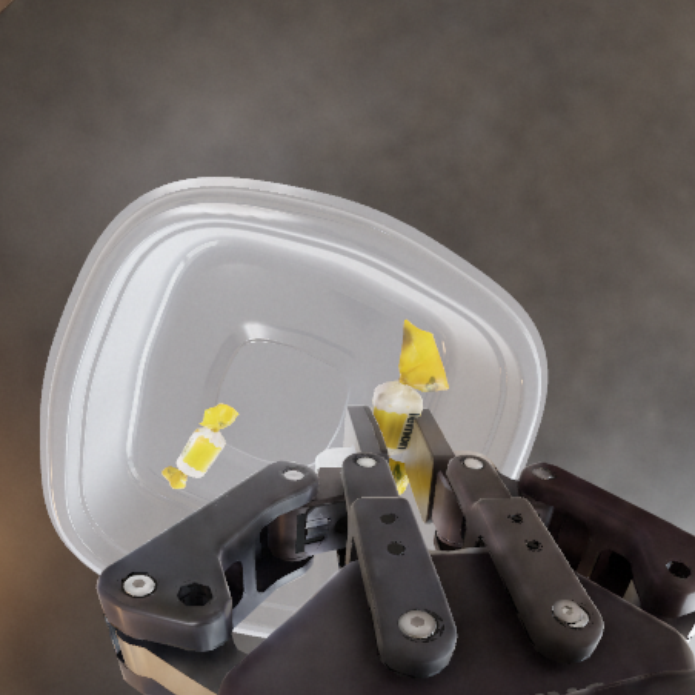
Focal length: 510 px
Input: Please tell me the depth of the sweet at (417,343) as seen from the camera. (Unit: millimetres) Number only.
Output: 154
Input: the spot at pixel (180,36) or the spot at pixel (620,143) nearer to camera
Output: spot at pixel (180,36)
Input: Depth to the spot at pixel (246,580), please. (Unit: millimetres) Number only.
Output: 96
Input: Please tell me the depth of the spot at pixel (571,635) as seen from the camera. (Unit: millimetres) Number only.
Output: 62
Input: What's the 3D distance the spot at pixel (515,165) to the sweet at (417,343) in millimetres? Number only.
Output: 102
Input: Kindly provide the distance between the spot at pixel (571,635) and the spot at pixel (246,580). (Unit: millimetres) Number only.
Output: 65
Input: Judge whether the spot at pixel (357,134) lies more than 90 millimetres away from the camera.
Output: yes
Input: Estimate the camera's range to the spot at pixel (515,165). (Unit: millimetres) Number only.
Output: 199
